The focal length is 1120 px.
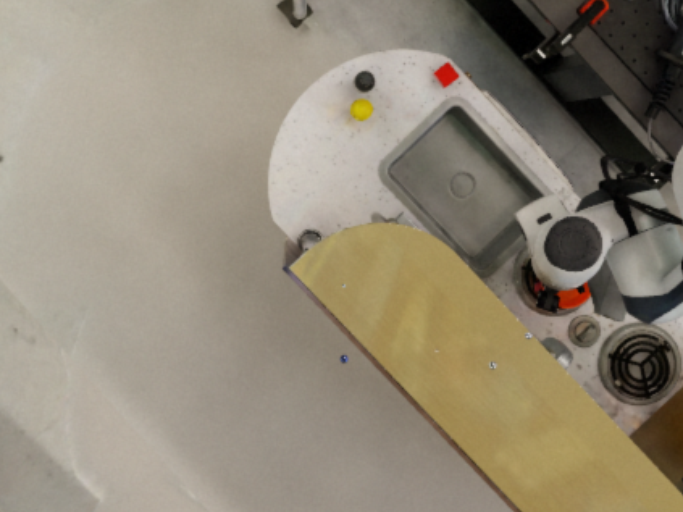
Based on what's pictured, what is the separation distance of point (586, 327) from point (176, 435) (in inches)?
38.68

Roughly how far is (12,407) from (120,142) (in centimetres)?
60.6

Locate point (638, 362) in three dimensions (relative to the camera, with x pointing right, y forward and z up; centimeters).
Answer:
(48.1, 183.3, -17.2)

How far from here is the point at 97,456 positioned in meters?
2.40

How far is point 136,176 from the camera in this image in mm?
2341

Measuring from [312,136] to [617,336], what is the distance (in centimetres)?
58.9

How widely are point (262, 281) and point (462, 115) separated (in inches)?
28.49

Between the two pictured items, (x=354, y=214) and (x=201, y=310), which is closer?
(x=354, y=214)

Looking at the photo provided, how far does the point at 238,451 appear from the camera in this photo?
2.41 metres

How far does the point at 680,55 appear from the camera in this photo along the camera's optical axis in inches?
63.38

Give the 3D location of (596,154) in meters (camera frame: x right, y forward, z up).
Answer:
(0.540, 2.374, 0.216)

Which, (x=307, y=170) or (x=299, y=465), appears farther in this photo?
(x=299, y=465)

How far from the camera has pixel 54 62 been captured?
7.577ft

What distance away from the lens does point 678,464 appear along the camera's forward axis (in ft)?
5.43

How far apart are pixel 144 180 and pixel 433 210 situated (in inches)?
29.12

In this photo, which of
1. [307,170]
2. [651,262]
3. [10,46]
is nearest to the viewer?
[651,262]

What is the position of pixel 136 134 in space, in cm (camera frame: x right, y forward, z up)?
(-42.8, 233.2, 25.3)

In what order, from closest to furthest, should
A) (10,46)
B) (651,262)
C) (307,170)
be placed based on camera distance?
(651,262)
(307,170)
(10,46)

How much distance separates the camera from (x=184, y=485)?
241.5cm

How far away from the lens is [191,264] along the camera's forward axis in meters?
2.37

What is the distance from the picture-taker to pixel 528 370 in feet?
4.61

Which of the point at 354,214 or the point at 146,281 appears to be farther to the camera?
the point at 146,281

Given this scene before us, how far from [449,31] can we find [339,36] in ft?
0.76
